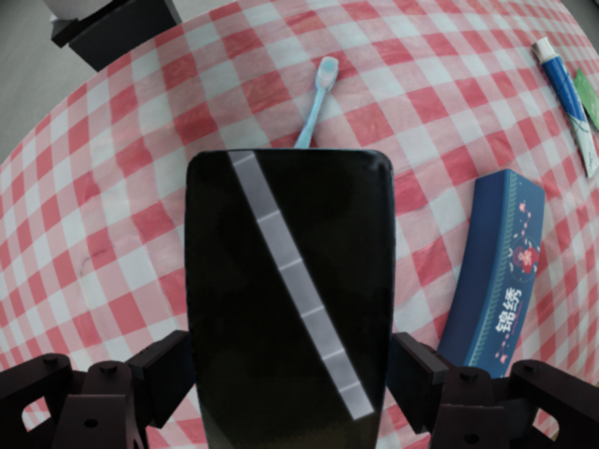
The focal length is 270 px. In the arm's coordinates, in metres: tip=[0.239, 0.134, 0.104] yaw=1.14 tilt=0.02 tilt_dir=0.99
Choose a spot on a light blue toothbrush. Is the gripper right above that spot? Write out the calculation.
Light blue toothbrush: at (327, 81)
Going straight down, the gripper lands at: (291, 304)
Error right in the image ~ 0.027 m
Error up in the image ~ 0.164 m
Image right, in the arm's axes = (cos(yaw), sin(yaw)) = (cos(1.14), sin(1.14)) = (0.418, 0.909)
Image up, in the arm's axes = (-sin(yaw), cos(yaw)) = (-0.909, 0.418)
Move = error right * image right + error up * image up = 0.027 * (0.418, 0.909) + 0.164 * (-0.909, 0.418) = (-0.138, 0.093) m
New position = tip + move = (0.239, 0.134) + (-0.138, 0.093) = (0.101, 0.227) m
Distance to move = sqrt((-0.138)**2 + 0.093**2) = 0.166 m
Lined up (within 0.02 m)? 0.166 >= 0.02, so no
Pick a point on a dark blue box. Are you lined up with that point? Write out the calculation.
Dark blue box: at (467, 340)
Going straight down, the gripper lands at: (291, 304)
Error right in the image ~ 0.125 m
Error up in the image ~ -0.027 m
Image right, in the arm's axes = (cos(yaw), sin(yaw)) = (cos(1.14), sin(1.14)) = (0.418, 0.909)
Image up, in the arm's axes = (-sin(yaw), cos(yaw)) = (-0.909, 0.418)
Move = error right * image right + error up * image up = 0.125 * (0.418, 0.909) + (-0.027) * (-0.909, 0.418) = (0.077, 0.102) m
New position = tip + move = (0.239, 0.134) + (0.077, 0.102) = (0.316, 0.236) m
Distance to move = sqrt(0.077**2 + 0.102**2) = 0.128 m
Lined up (within 0.02 m)? 0.128 >= 0.02, so no
